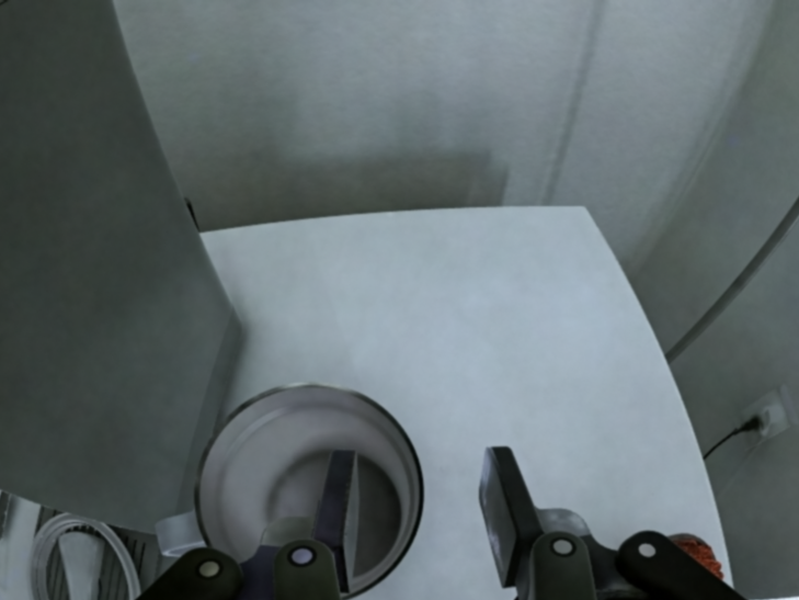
### Sideways distance, fingertips to the surface at 147,323?
Left by 0.122 m

### Along the approach axis, how far is the surface at 147,323 ahead of the jaws?
About 0.059 m

### which closer to fingertip, the surface at 460,214 or the surface at 105,139
The surface at 105,139

